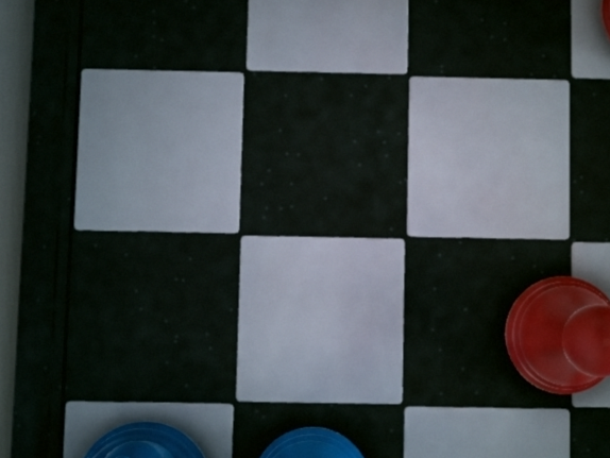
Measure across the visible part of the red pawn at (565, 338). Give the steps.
Real span: about 1.5 cm
Edge pixels: (526, 378), (607, 296)
Span in pixels = sqrt((607 - 526)^2 + (378 - 296)^2) = 115 px
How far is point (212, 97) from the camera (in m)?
0.117
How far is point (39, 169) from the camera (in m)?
0.117
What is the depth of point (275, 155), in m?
0.117
